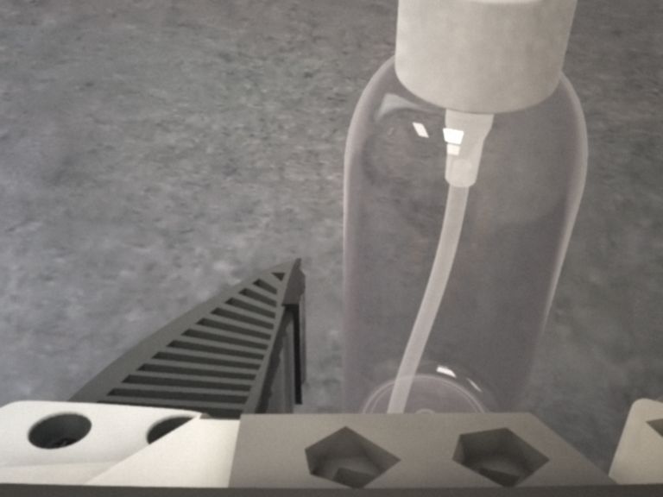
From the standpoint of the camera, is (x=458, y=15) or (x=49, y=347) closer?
(x=458, y=15)

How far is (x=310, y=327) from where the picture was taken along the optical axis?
19.6 centimetres

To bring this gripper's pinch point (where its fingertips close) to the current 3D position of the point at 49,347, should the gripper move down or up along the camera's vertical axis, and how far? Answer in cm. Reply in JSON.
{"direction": "down", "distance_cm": 2.0}

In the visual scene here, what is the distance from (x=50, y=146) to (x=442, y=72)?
0.189 meters

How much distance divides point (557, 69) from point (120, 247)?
0.149m

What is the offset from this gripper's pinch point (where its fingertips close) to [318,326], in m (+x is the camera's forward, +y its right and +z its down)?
(0.070, -0.013, 0.015)

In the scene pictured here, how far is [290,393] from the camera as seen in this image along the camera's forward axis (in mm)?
103

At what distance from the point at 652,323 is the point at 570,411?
3.8 cm

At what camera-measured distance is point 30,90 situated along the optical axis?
279 millimetres

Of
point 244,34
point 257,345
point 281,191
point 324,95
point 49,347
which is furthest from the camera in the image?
point 244,34

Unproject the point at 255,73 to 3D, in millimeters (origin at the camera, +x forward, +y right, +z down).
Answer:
(287, -29, -66)

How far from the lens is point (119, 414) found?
7.2 centimetres

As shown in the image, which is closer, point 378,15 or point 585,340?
point 585,340

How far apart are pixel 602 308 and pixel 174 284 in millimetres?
114

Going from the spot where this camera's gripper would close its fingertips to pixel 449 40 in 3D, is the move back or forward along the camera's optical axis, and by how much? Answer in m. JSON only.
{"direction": "back", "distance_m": 0.031}

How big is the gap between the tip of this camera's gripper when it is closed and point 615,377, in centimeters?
8.6

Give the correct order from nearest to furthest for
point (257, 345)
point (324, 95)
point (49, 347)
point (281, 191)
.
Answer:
point (257, 345) < point (49, 347) < point (281, 191) < point (324, 95)

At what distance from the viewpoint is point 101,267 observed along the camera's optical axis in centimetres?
21.2

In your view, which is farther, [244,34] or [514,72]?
[244,34]

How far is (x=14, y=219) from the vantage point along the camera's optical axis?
0.227 metres

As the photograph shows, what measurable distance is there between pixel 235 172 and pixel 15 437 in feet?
0.588

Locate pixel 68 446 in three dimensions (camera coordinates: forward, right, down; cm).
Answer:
(6.8, -2.3, 1.8)

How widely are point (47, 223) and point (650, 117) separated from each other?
202 mm

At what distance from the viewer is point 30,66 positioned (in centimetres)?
29.2

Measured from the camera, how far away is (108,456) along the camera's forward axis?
2.62 inches

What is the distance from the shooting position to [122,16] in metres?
0.321

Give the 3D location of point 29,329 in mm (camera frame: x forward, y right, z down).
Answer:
(196, -77, 21)
